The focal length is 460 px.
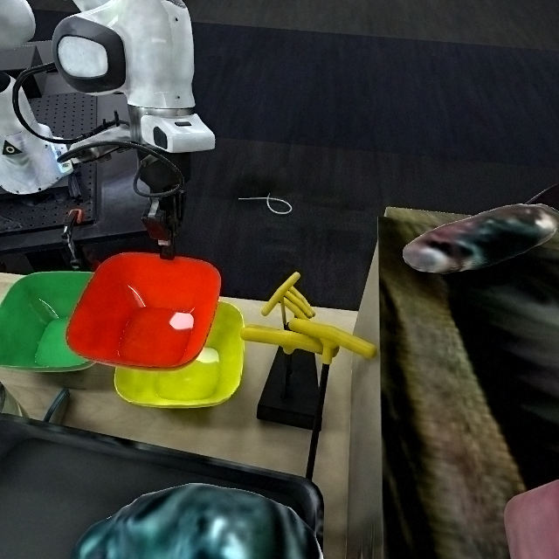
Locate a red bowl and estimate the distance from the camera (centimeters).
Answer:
[157, 305], 75.8 centimeters

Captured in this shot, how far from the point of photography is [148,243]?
7.336ft

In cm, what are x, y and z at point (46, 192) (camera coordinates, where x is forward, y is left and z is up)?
(108.8, 54.6, 20.4)

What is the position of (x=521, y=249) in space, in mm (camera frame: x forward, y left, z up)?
(543, -284, 35)

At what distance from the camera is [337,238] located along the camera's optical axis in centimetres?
229.7

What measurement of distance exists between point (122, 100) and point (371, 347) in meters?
1.240

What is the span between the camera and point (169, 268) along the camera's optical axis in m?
0.739

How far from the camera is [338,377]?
81.0 centimetres

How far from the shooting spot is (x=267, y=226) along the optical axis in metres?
2.338

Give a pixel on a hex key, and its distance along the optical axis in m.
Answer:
[342, 340], 0.570 m

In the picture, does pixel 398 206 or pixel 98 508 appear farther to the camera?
pixel 398 206

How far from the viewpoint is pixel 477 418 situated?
0.429m

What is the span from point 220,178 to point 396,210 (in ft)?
6.787

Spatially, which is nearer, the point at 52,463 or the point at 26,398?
the point at 52,463

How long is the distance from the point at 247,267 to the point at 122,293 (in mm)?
1417

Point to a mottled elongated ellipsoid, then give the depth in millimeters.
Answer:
(523, 231), 550 millimeters

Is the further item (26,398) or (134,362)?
(26,398)

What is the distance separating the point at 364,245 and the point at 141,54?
5.956ft

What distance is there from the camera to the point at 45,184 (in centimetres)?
107.6

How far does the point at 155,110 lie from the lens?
58.4 cm
